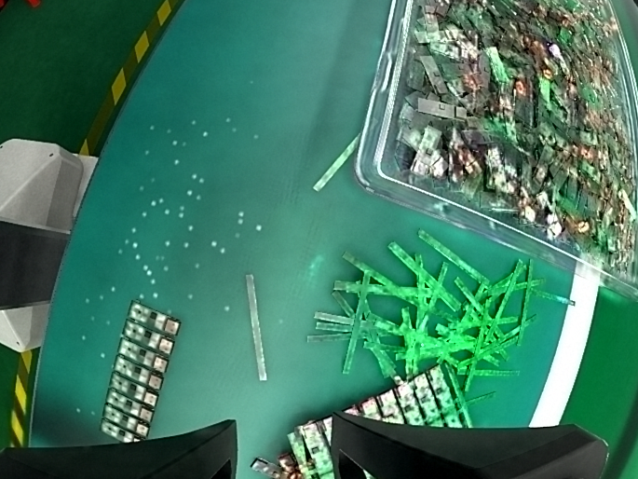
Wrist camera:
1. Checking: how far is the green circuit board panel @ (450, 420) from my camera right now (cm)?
I'd say 18.1 cm.
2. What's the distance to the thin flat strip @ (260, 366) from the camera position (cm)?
17.9 cm or so.
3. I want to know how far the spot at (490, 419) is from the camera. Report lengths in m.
The depth is 0.201 m.
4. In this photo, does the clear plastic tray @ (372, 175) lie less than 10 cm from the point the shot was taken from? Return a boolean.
False
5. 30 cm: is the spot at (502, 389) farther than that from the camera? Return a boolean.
False
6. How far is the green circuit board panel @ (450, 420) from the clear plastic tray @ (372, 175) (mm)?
Straight line: 158 mm.
